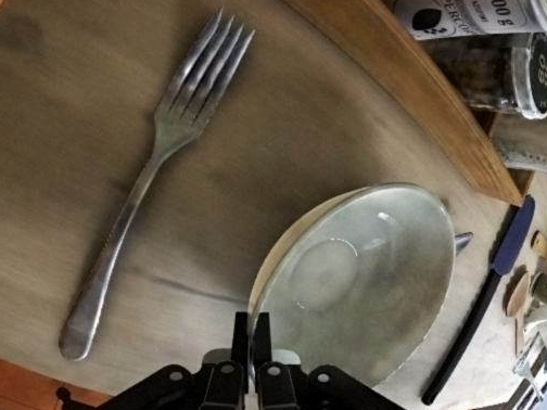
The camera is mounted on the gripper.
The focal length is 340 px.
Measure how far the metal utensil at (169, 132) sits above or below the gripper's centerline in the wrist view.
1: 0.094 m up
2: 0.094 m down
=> 1
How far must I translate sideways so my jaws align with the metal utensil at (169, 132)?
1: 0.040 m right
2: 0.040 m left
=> 2
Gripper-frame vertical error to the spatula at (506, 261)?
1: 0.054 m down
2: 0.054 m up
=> 1
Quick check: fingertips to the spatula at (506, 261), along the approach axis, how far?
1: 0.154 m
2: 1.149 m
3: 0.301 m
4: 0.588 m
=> 1
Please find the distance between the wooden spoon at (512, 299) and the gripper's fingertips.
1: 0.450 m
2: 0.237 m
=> 1
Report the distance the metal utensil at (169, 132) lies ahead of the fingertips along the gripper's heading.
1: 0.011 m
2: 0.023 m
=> 2
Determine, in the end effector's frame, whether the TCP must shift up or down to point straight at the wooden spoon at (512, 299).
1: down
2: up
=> 1
